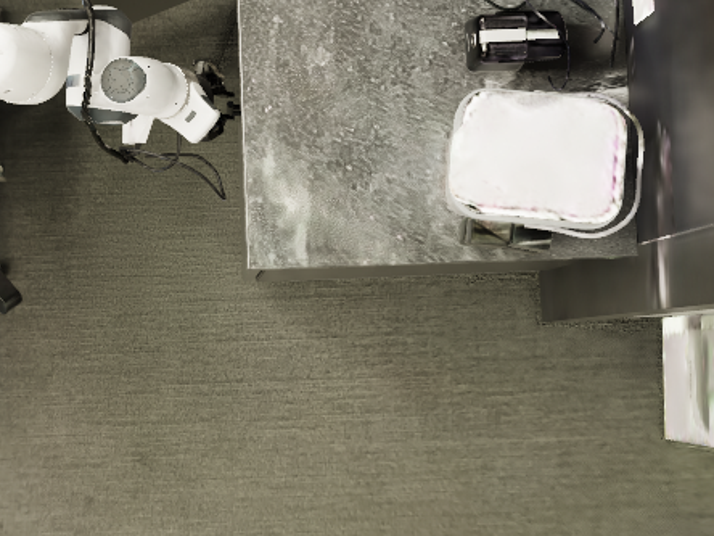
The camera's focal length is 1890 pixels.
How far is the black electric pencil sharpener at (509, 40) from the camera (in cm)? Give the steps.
Physical span ≈ 15.6 cm
Edges: (464, 43), (562, 38)
Span in the image = √((562 - 464)² + (43 - 38)²) = 98 px
Distance = focal length × physical span / span in the image = 1890 × 15.6 / 98 = 300.9 cm
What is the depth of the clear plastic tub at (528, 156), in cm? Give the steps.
Physical span ≈ 20.1 cm
Edges: (541, 228), (548, 92)
Span in the image = √((548 - 541)² + (228 - 92)²) = 136 px
Distance = focal length × physical span / span in the image = 1890 × 20.1 / 136 = 279.3 cm
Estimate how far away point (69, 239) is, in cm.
386.2
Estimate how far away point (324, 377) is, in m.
3.837
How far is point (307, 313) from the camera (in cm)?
385.1
